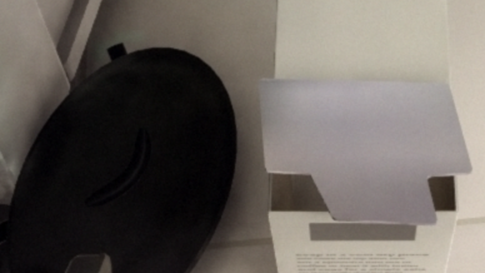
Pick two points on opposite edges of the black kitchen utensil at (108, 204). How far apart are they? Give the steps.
Actual span ≈ 6.8 cm
Edge pixels: (17, 178), (213, 235)
Span in pixels = √((213 − 17)² + (235 − 178)²) = 204 px
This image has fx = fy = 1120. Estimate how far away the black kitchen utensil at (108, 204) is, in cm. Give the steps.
Depth = focal length × actual span ÷ span in pixels = 1120 × 6.8 ÷ 204 = 37.3 cm
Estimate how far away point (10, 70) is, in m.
0.35
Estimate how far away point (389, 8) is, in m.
0.25
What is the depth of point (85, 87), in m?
0.38
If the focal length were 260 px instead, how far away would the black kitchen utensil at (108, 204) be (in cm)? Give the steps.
Depth = focal length × actual span ÷ span in pixels = 260 × 6.8 ÷ 204 = 8.7 cm
